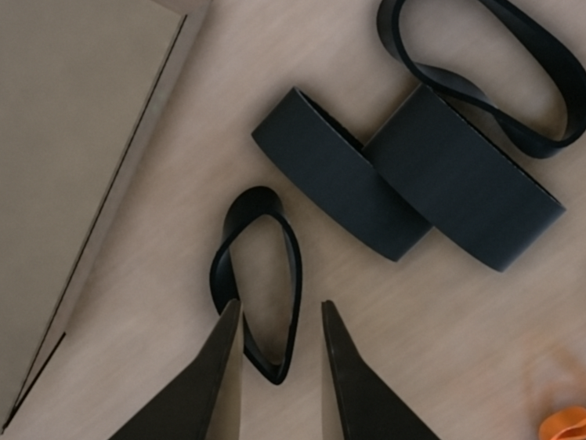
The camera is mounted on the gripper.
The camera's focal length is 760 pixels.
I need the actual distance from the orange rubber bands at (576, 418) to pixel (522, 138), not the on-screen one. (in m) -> 0.076m
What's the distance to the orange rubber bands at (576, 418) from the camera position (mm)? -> 199mm
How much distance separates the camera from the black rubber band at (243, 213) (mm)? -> 195mm
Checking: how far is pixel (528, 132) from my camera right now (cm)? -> 18.1cm
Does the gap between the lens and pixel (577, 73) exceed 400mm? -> no
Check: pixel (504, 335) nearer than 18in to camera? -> yes
